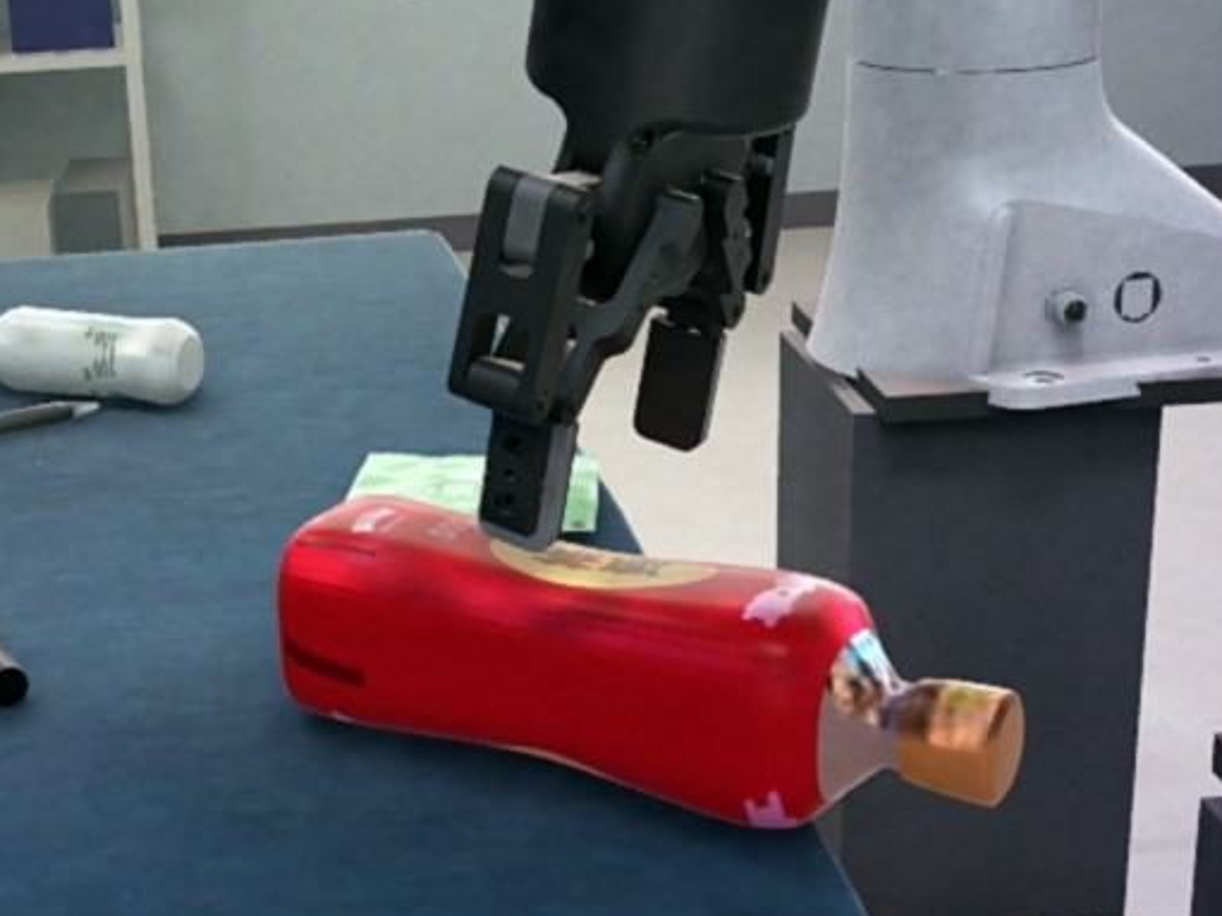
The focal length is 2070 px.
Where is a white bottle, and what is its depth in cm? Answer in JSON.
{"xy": [44, 336], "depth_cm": 97.8}
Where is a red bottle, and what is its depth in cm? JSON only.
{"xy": [814, 694], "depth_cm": 54.6}
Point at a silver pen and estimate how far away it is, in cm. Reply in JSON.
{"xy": [63, 412], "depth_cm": 95.1}
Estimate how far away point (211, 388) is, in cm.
99.7
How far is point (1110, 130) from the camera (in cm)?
92.1
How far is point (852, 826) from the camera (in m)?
0.99
